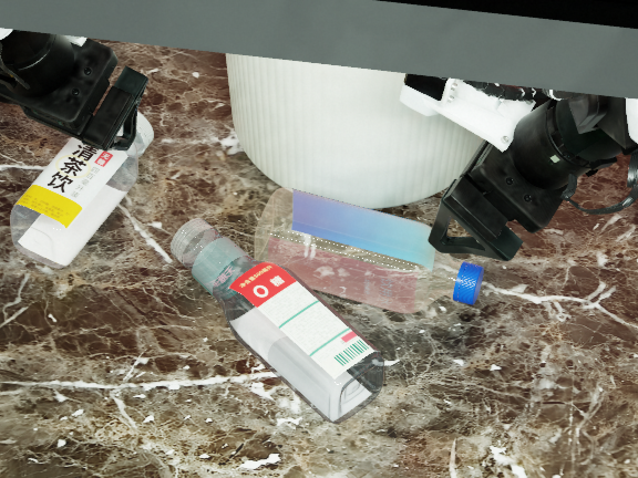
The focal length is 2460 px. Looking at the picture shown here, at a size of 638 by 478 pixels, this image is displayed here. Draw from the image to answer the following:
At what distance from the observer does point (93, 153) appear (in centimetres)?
197.2

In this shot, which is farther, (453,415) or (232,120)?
(232,120)

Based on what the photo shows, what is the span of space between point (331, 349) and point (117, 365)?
175 mm

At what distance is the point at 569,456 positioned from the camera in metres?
1.853

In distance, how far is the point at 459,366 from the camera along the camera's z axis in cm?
190.7

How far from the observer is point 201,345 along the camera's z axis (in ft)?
6.282

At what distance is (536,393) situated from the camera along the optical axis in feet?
6.206

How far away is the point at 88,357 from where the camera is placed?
190.5 cm

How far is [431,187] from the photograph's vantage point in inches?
78.97

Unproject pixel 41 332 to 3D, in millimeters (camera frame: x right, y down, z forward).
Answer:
(-217, 73, 1920)

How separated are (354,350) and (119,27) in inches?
39.04

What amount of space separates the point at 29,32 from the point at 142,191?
32.4 cm

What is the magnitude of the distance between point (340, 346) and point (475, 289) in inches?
5.16

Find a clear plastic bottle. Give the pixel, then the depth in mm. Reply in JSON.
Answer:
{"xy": [319, 234], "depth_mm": 1914}

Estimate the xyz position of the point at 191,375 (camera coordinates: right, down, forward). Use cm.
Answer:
(-9.9, 10.5, 189.6)

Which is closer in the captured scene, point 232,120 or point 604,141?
point 604,141

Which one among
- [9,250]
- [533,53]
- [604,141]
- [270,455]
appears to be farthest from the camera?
[9,250]

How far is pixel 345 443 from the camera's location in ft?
6.092
